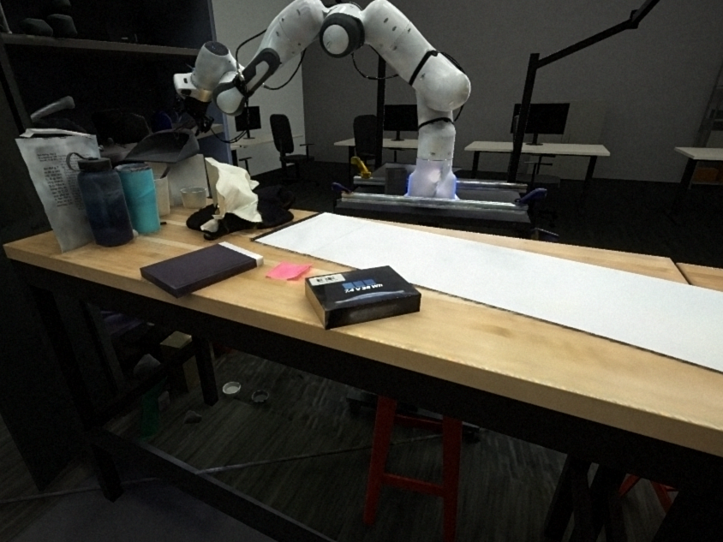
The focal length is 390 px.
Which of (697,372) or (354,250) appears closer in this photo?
(697,372)

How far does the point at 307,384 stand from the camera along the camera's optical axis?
1.977m

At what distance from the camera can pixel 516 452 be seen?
64.46 inches

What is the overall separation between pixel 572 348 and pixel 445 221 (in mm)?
662

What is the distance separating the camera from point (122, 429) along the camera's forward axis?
1.672 m

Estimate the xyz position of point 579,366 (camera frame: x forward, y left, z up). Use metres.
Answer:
(0.563, -0.303, -0.134)

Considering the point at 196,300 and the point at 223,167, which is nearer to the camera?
the point at 196,300

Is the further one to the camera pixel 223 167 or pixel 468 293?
pixel 223 167

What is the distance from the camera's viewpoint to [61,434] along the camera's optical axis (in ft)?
4.582

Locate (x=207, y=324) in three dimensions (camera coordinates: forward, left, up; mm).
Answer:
(756, 311, -107)

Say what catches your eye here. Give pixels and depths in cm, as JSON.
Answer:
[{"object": "crumpled cream cloth", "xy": [241, 199], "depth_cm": 104.5}, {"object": "dark purple flat box", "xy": [235, 262], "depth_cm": 81.8}, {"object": "grey dustpan", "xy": [174, 144], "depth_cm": 137.2}, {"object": "dark water bottle", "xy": [101, 187], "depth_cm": 87.5}, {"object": "long white sheet", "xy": [629, 310], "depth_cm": 69.9}, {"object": "red stool", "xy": [382, 439], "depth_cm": 119.3}]

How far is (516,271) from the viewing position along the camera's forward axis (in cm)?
83.4

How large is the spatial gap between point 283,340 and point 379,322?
0.588 feet

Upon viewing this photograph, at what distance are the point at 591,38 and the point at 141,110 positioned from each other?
2.052m

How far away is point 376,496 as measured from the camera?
1.283 m

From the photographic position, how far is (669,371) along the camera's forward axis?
561mm

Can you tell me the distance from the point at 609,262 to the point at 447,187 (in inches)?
19.57

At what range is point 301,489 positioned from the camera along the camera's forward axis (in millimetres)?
1447
